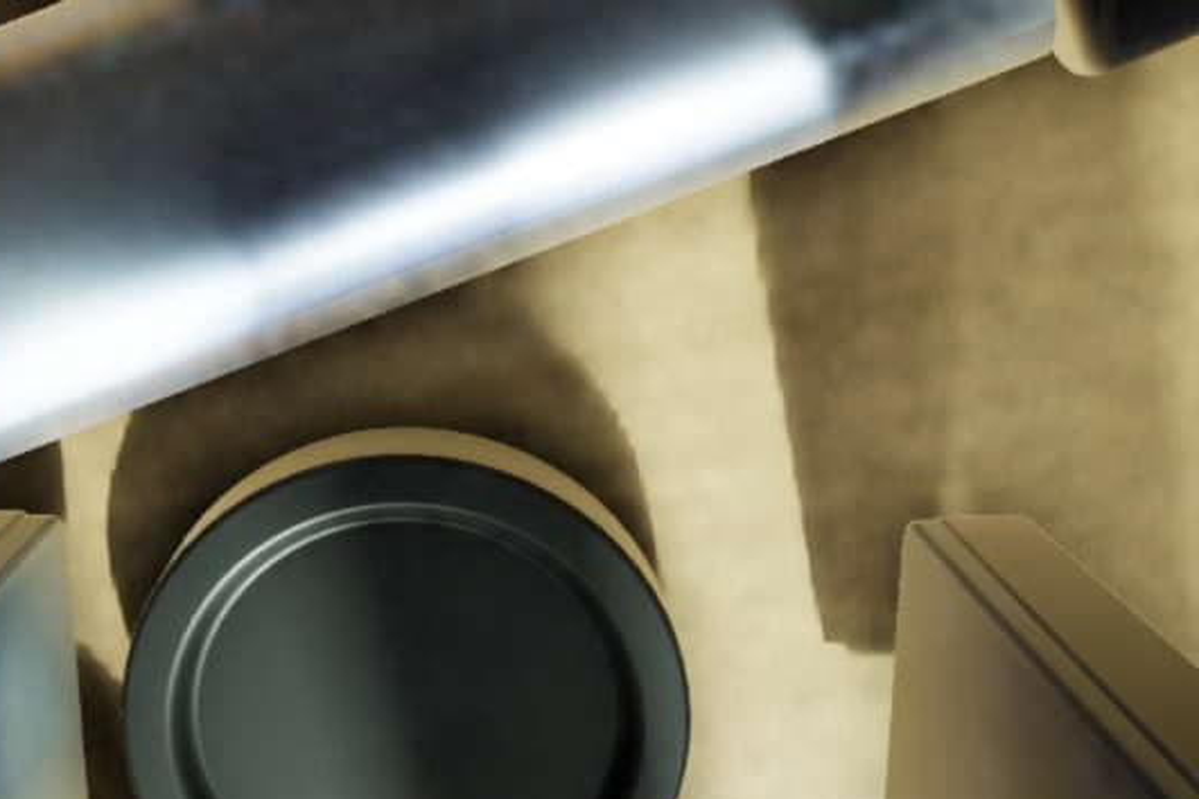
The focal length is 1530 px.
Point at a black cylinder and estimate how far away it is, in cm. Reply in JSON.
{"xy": [407, 716], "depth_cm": 8.7}
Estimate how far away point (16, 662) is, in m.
0.073
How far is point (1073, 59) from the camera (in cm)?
6.9
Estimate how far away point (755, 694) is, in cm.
9.2
